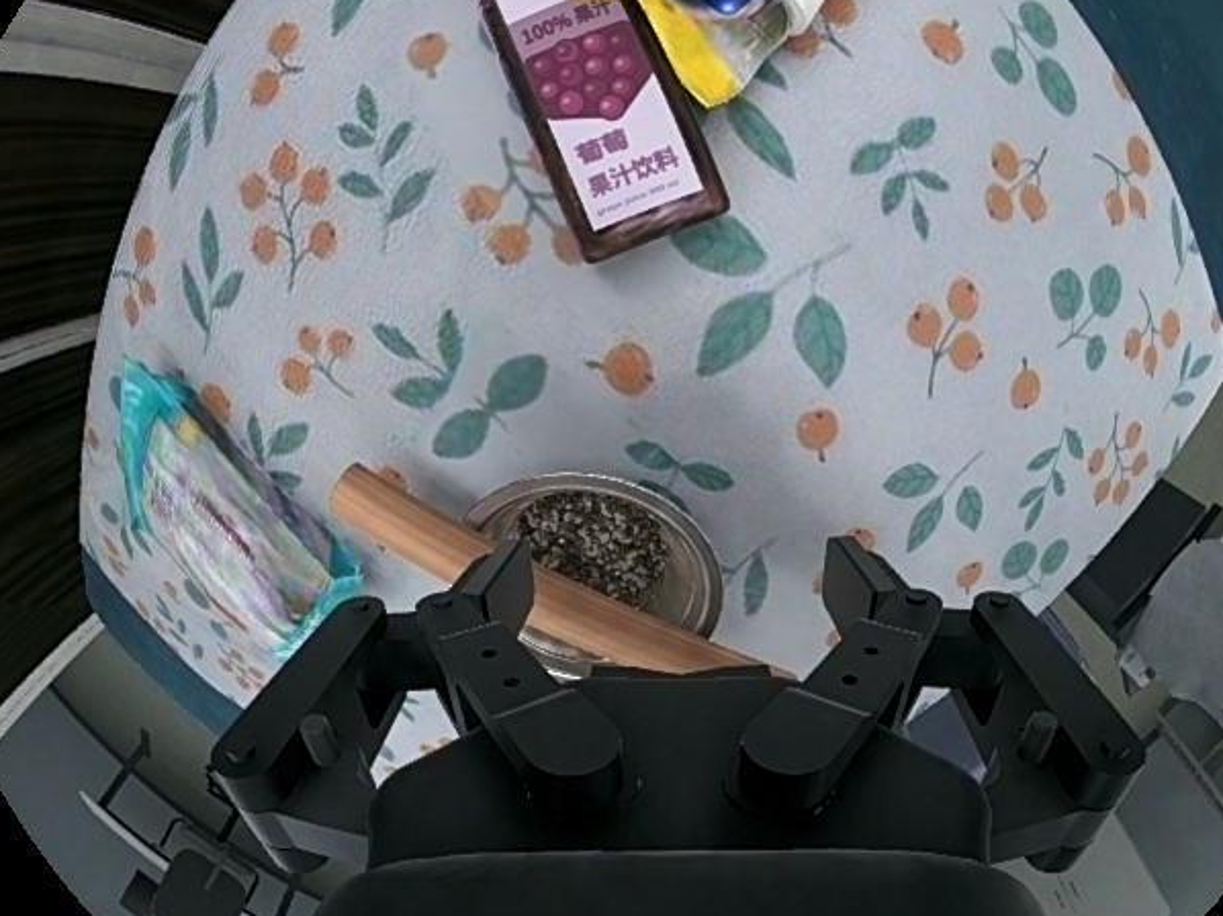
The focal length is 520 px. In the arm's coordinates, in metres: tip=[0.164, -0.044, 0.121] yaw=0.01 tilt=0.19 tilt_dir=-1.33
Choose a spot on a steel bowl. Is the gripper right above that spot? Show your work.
Steel bowl: pixel (684, 602)
Going straight down, the gripper lands at: (666, 431)
Offset right in the image ≈ 0.006 m
Offset up in the image ≈ -0.082 m
Image right, in the arm's axes = (cos(yaw), sin(yaw)) = (cos(0.01), sin(0.01)) = (1.000, 0.010)
Image up, in the arm's axes = (-sin(yaw), cos(yaw)) = (-0.010, 1.000)
Move = offset right × image right + offset up × image up = 0.006 × (1.000, 0.010) + (-0.082) × (-0.010, 1.000) = (0.007, -0.082) m
New position = tip + move = (0.164, -0.044) + (0.007, -0.082) = (0.171, -0.126) m
Distance to move = √(0.007² + (-0.082)²) = 0.082 m
Lined up (within 0.02 m)? 0.082 ≥ 0.02, so no
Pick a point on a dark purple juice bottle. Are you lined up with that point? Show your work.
Dark purple juice bottle: pixel (610, 68)
Going straight down, the gripper lands at: (666, 431)
Offset right in the image ≈ -0.018 m
Offset up in the image ≈ 0.159 m
Image right, in the arm's axes = (cos(yaw), sin(yaw)) = (cos(0.01), sin(0.01)) = (1.000, 0.010)
Image up, in the arm's axes = (-sin(yaw), cos(yaw)) = (-0.010, 1.000)
Move = offset right × image right + offset up × image up = -0.018 × (1.000, 0.010) + 0.159 × (-0.010, 1.000) = (-0.020, 0.159) m
New position = tip + move = (0.164, -0.044) + (-0.020, 0.159) = (0.144, 0.115) m
Distance to move = √((-0.020)² + 0.159²) = 0.160 m
Lined up (within 0.02 m)? 0.160 ≥ 0.02, so no
